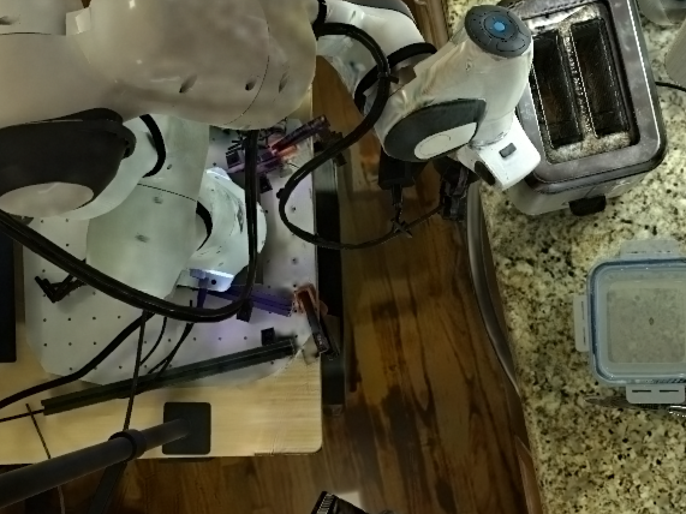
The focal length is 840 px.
In camera coordinates, the spot at 394,365 has a depth of 2146 mm.
Taking the spot at 83,195 as the reference, the spot at 430,107 is farther away by 210 mm.
Of the spot at 473,446 and the spot at 102,24, the camera is farther from the spot at 473,446.
Going straight from the spot at 83,195 to the spot at 430,107 covers 360 mm.
